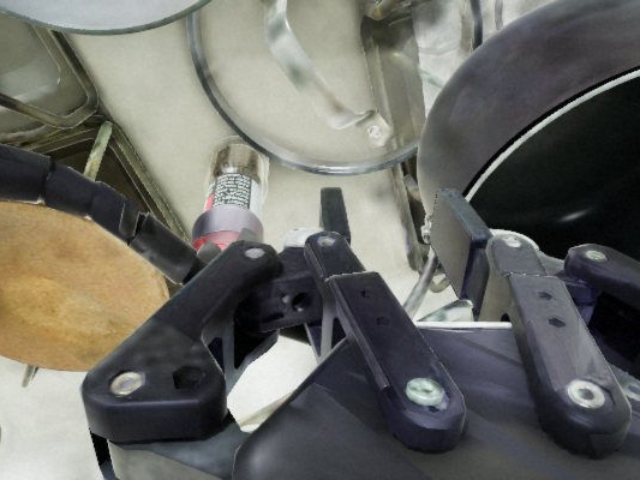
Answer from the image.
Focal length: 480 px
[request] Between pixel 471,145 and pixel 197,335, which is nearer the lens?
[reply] Pixel 197,335
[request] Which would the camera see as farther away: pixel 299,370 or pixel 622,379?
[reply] Pixel 299,370
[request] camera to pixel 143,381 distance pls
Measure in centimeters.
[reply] 7.8 cm
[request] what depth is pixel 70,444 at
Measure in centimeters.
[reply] 47.8 cm
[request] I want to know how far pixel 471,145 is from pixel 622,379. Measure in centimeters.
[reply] 14.4 cm
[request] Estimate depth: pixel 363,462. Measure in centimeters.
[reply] 7.1 cm
